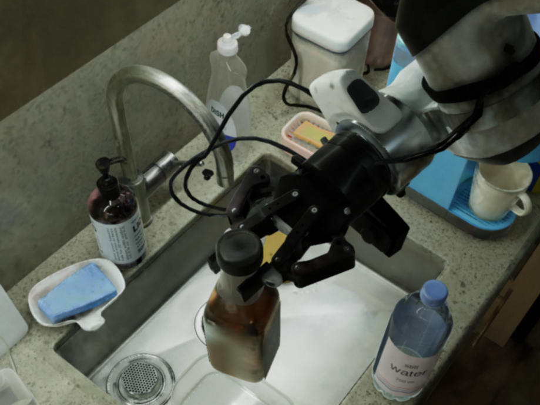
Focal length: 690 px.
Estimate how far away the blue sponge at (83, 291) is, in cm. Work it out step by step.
True span ~ 10.7 cm
Edge pixels: (45, 315), (106, 277)
Span in the image = sqrt((106 - 45)**2 + (315 - 277)**2) = 72 px
Depth = focal length * true span / span in the image = 690 * 10.7 / 72 = 102.5 cm
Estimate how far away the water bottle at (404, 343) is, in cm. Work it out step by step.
True span ~ 7.9 cm
Edge pixels: (383, 334), (438, 359)
Span in the image = sqrt((438 - 383)**2 + (359 - 334)**2) = 60 px
Depth = focal length * true span / span in the image = 690 * 7.9 / 60 = 90.8 cm
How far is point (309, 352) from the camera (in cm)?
122.6
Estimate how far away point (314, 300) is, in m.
1.29
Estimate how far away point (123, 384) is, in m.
1.14
